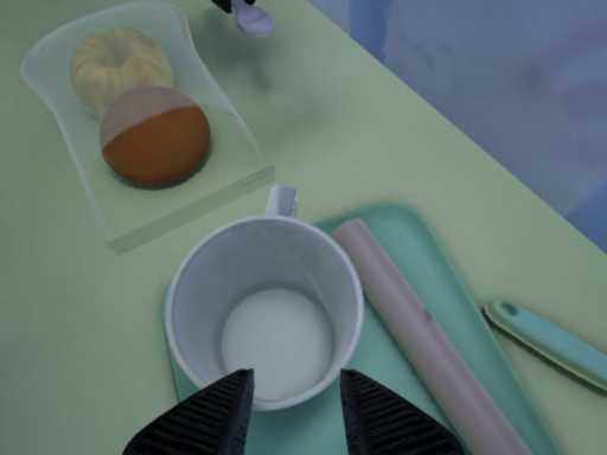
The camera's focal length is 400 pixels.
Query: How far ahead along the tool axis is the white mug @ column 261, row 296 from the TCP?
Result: About 14.4 cm
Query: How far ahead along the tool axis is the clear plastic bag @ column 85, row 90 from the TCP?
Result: About 20.7 cm
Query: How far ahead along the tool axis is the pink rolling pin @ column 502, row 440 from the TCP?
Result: About 5.7 cm
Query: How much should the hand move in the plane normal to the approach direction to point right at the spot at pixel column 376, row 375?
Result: Right by 5.4 cm, then down by 8.3 cm
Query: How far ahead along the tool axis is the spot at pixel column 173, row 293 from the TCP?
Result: About 5.2 cm
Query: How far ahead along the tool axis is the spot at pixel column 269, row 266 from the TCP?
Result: About 12.4 cm
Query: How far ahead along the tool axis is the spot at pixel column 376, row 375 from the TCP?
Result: About 10.7 cm
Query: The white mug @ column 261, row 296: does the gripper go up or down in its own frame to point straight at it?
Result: Down
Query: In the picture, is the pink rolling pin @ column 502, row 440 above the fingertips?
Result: No
